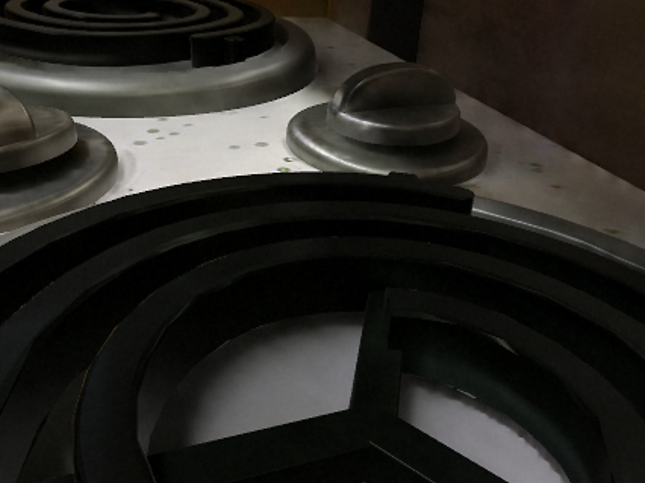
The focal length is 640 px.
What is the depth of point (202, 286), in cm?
7.4
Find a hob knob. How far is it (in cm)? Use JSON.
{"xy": [376, 90], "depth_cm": 15.9}
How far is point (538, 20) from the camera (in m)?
0.187
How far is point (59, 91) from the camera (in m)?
0.172
